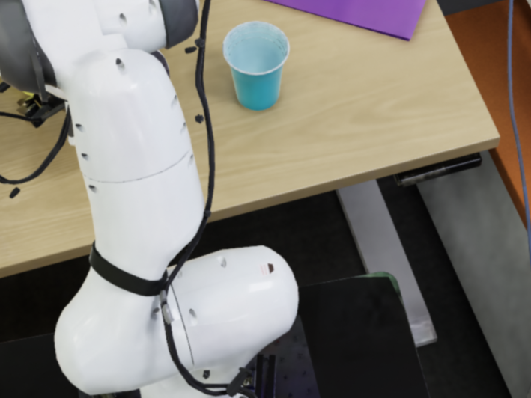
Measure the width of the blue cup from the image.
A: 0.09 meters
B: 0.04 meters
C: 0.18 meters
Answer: A
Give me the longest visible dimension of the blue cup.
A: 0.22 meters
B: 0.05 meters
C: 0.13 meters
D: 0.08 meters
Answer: C
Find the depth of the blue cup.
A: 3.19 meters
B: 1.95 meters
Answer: B
